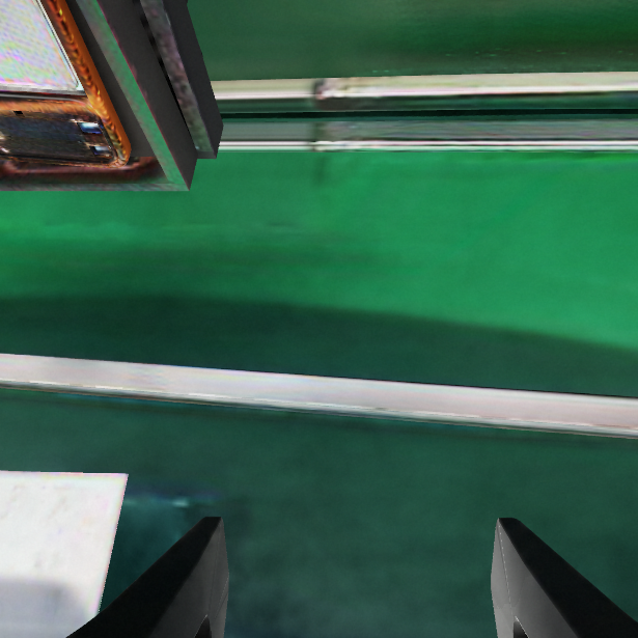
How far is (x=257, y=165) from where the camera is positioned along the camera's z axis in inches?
26.78

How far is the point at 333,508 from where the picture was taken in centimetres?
53.6

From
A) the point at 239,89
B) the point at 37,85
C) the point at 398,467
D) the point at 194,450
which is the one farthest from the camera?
the point at 239,89

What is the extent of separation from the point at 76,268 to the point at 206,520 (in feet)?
1.979

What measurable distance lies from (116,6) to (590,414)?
0.367m

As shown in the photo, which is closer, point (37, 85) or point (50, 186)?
point (37, 85)

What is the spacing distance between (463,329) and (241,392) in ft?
0.616

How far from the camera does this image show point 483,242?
1.976 ft

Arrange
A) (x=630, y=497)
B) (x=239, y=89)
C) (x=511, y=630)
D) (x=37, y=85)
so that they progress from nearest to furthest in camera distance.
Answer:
(x=511, y=630) → (x=37, y=85) → (x=630, y=497) → (x=239, y=89)

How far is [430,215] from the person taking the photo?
62.3cm

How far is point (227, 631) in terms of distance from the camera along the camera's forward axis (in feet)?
1.687

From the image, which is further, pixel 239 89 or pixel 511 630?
pixel 239 89

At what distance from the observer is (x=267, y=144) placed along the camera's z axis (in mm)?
618

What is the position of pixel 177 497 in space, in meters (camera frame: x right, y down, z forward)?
(-0.111, 0.140, 0.562)

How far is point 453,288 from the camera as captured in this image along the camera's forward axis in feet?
1.938

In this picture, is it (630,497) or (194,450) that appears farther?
(194,450)

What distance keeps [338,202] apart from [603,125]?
228 mm

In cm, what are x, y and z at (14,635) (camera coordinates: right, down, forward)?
(-16.6, 17.2, 39.0)

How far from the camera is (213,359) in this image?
60.5cm

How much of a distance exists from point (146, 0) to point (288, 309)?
1.171ft

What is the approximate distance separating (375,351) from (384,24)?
0.830ft

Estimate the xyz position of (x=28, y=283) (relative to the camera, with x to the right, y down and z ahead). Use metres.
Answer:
(-0.271, -0.033, 0.670)

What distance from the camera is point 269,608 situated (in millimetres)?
515
